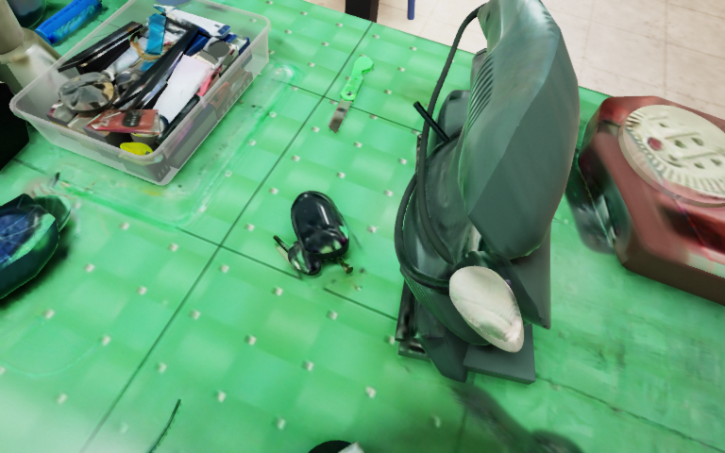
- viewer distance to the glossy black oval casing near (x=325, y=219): 34.1 cm
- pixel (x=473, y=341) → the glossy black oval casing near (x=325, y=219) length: 14.4 cm
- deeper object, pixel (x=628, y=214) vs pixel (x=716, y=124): Pixel (x=716, y=124)
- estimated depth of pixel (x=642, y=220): 34.3 cm
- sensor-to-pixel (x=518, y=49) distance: 22.4 cm
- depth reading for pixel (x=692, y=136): 38.7 cm
